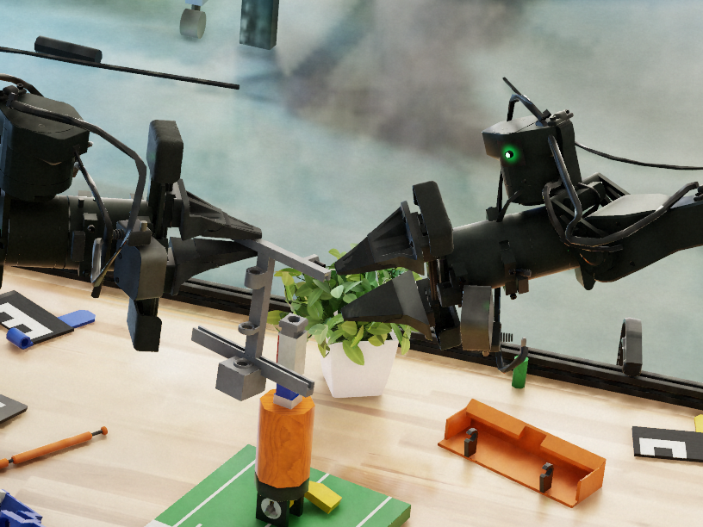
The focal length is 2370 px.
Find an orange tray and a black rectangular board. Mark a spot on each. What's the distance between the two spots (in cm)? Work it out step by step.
Orange tray: pixel (473, 430), depth ≈ 218.6 cm
Black rectangular board: pixel (697, 449), depth ≈ 224.4 cm
Difference across the image ≈ 21.4 cm
Depth difference = 224.4 - 218.6 = 5.8 cm
Total distance = sqrt(difference across the image^2 + depth difference^2) = sqrt(21.4^2 + 5.8^2) = 22.2 cm
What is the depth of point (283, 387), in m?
1.99
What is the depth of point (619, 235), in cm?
187.7
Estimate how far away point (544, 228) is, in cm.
195.2
